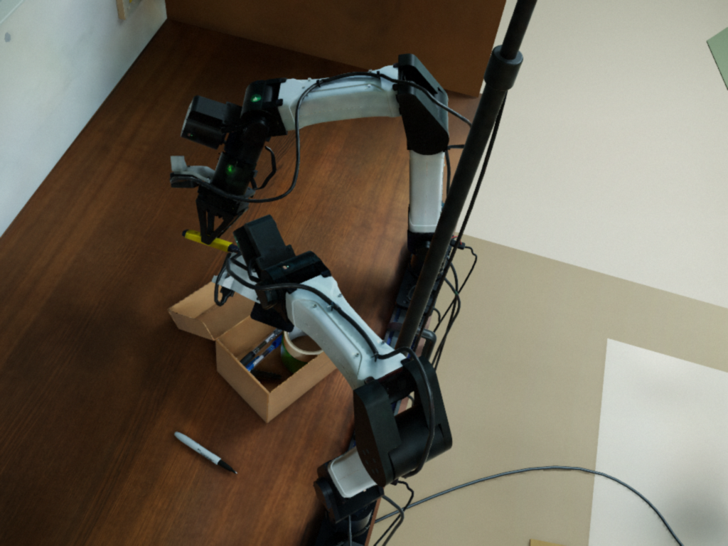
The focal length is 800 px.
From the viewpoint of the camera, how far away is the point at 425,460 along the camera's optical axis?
0.85 m

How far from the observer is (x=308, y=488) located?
1261mm

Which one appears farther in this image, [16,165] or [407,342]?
[16,165]

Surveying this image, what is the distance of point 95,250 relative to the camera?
1487 millimetres

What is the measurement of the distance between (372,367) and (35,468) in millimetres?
665

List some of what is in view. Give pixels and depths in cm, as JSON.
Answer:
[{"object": "thin black cable", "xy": [498, 119], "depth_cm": 87.7}, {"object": "yellow highlighter", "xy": [190, 232], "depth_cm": 131.2}]

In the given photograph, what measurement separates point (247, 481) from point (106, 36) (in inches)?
38.35

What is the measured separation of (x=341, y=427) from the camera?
4.364ft

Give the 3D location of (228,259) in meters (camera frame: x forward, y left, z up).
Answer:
(1.032, 0.175, 0.017)

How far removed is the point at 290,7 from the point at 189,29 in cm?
27.0

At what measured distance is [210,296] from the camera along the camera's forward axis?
142.2 centimetres

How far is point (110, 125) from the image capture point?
1.68 meters

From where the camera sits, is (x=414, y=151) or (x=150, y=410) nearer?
(x=414, y=151)

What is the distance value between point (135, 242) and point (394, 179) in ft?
1.79

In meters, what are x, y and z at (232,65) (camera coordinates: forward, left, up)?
(1.844, 0.303, 0.481)

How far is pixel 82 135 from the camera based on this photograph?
1657 mm

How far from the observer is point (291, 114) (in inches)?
46.09

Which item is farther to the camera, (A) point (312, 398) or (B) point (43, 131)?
(B) point (43, 131)
